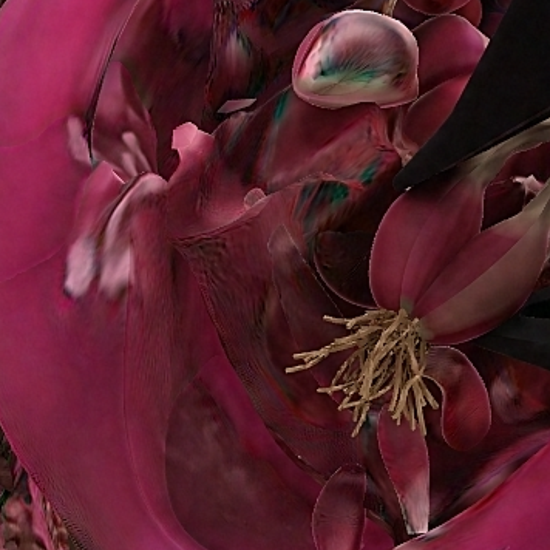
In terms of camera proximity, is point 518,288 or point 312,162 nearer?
point 518,288

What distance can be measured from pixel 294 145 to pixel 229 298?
0.163 ft

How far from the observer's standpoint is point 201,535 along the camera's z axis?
187 mm

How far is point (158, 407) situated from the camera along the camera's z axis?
6.95 inches

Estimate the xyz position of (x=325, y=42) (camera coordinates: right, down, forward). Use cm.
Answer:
(1.0, -5.4, 11.0)

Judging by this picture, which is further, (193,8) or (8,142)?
(193,8)

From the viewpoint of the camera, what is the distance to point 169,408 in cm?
18.5

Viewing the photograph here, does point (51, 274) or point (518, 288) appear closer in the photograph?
point (518, 288)

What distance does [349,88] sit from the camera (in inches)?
4.55

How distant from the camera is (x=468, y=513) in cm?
13.8

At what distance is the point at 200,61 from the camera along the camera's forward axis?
0.19 meters

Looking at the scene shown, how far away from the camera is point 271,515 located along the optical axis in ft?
0.64

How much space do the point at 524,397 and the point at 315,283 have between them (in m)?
0.09

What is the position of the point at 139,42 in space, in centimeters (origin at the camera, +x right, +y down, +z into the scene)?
(-5.4, -8.8, 17.9)

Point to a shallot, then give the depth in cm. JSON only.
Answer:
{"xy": [340, 521], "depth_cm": 16.3}

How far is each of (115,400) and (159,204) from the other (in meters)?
0.06

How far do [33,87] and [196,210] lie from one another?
0.07m

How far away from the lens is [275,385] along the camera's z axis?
6.84 inches
